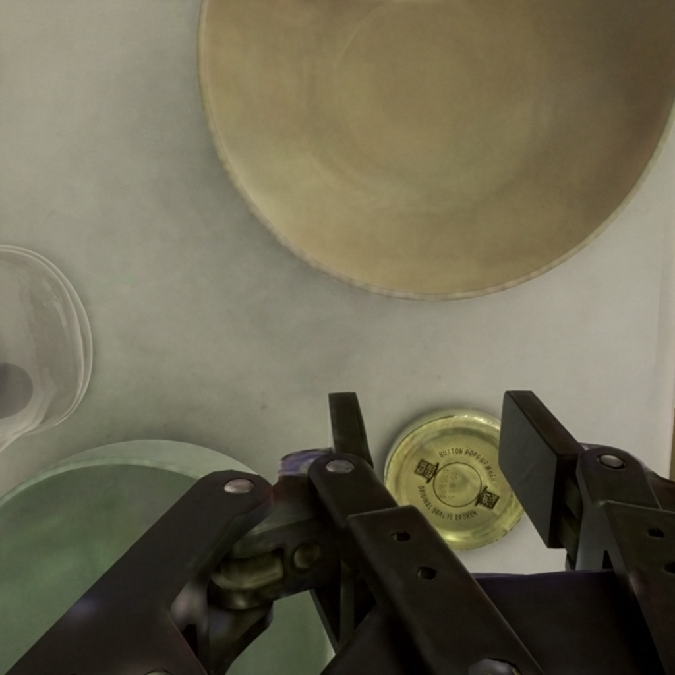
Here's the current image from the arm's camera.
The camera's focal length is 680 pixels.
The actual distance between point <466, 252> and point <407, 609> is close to 18.8cm.
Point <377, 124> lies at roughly 27.9cm from the camera.
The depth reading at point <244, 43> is 23.8cm.
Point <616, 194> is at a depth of 21.9cm.
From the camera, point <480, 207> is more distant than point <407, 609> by 19.0cm.
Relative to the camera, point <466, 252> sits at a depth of 25.5cm.
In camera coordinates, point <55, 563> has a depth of 31.2cm.
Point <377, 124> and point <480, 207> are 5.4cm apart.
